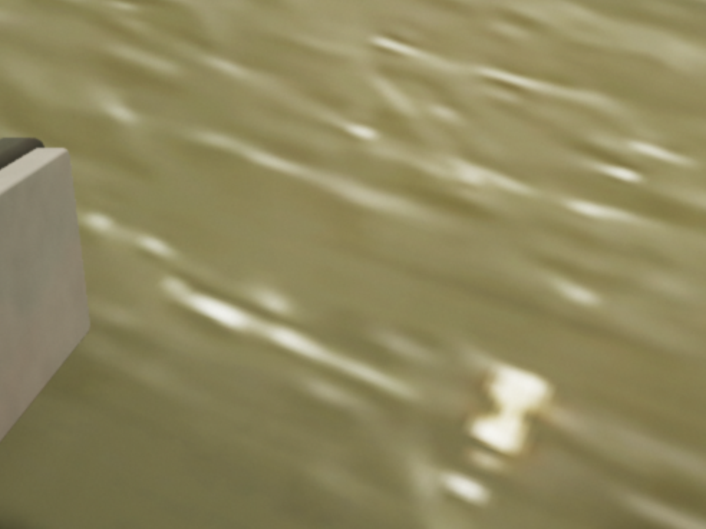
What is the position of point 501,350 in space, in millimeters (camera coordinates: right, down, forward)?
(23, 13, 144)

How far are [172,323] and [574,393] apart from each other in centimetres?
6.3

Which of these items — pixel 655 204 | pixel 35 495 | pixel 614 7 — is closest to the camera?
pixel 35 495

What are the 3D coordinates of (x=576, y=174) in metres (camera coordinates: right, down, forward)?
(0.040, -0.016, 0.171)

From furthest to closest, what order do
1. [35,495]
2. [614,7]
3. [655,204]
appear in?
[614,7] > [655,204] > [35,495]

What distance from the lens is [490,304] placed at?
0.494 ft

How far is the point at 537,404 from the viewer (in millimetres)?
137

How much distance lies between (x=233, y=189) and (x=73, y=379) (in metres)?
0.046

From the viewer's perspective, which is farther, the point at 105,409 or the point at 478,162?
the point at 478,162

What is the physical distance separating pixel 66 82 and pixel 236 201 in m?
0.053

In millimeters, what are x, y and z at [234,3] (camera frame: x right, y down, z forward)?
(-27, -59, 215)

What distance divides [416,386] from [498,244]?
3.3 centimetres

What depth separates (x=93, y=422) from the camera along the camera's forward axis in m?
0.138

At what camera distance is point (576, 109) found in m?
0.184

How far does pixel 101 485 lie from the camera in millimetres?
131

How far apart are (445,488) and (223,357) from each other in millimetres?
40

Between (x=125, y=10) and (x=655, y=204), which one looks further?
(x=125, y=10)

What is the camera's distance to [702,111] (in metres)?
0.182

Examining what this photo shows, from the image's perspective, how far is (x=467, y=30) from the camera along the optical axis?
0.669 feet

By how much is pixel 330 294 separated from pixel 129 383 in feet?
0.113

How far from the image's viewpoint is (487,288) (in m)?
0.153

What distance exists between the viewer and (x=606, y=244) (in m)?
0.159

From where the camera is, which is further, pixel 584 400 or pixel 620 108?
pixel 620 108
